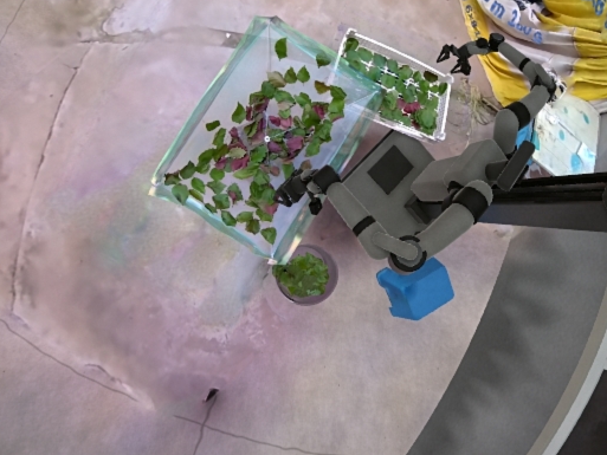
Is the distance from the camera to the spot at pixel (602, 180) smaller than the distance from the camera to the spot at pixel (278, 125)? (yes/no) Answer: Yes
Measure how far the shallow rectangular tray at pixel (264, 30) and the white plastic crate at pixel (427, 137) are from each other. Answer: 0.90 metres
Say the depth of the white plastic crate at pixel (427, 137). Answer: 1.39 metres
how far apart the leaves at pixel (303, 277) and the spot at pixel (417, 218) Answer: 0.60 metres
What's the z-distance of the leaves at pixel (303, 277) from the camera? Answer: 1.45 metres
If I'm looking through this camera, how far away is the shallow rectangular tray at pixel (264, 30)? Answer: 0.98 metres
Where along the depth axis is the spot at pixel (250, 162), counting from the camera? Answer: 1.24 metres
